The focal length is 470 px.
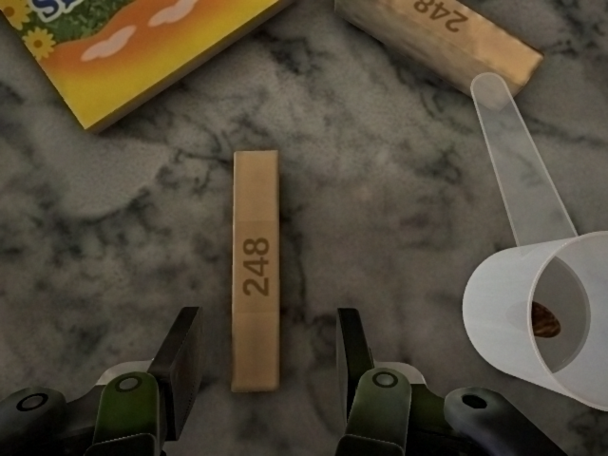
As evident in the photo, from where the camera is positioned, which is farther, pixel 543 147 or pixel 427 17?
pixel 543 147

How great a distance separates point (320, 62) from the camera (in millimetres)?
182

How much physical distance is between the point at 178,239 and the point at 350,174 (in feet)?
0.23

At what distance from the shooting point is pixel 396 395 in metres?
0.10

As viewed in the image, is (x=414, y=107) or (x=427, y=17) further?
(x=414, y=107)

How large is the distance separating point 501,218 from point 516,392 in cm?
6.3

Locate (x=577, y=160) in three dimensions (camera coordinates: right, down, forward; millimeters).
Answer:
(105, -26, 178)

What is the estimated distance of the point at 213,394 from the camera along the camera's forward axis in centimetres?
16.5

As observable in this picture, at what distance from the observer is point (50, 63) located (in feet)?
0.56

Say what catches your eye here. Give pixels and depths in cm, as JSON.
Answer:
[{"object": "block", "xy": [262, 311], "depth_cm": 14.4}]

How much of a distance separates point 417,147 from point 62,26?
0.14m

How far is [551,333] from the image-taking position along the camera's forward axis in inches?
6.31

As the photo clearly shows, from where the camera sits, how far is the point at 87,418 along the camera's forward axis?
0.10 m

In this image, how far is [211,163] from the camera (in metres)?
0.18

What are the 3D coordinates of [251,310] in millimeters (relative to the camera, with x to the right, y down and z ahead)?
(-16, 25, 144)

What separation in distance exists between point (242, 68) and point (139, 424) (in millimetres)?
135

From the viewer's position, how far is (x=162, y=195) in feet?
0.57
